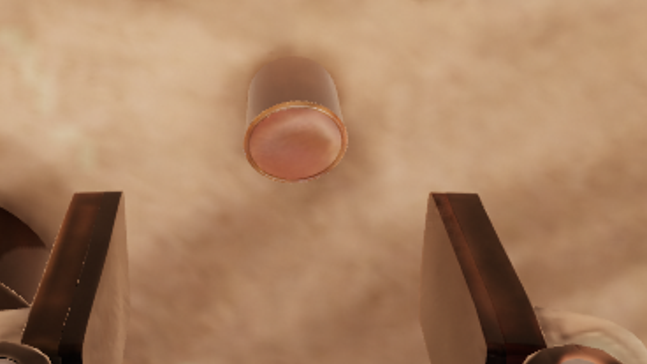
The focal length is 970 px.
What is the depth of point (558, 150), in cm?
21.1
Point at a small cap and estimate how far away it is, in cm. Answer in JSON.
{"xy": [306, 106], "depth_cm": 18.5}
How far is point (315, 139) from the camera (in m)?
0.191
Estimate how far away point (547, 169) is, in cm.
21.5
